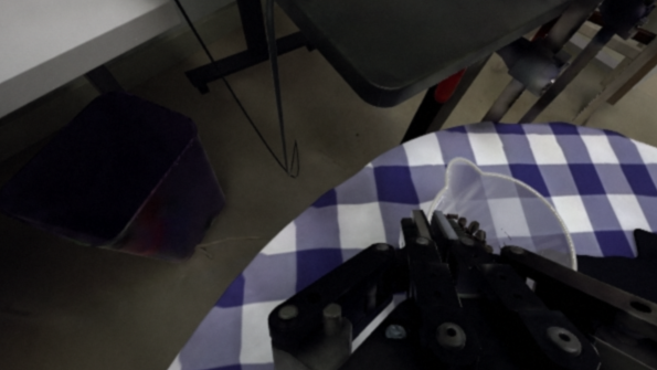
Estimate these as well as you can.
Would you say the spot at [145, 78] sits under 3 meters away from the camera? Yes.
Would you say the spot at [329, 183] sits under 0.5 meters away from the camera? No.
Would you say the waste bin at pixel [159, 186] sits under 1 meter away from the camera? Yes.
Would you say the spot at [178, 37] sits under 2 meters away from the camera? Yes.
